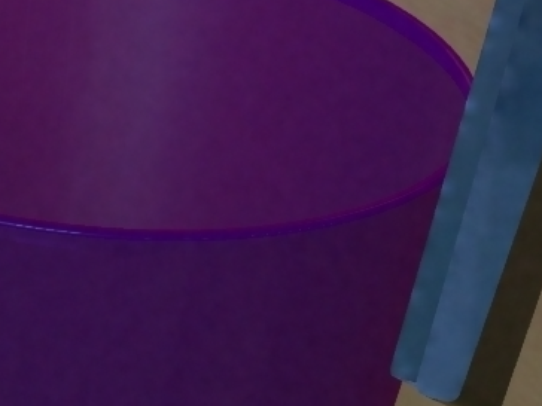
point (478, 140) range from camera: 42.6 cm.
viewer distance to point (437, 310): 42.5 cm.
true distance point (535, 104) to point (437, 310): 2.1 cm.
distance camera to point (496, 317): 42.7 cm.
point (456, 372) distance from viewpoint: 42.3 cm.
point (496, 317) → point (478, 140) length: 1.7 cm.
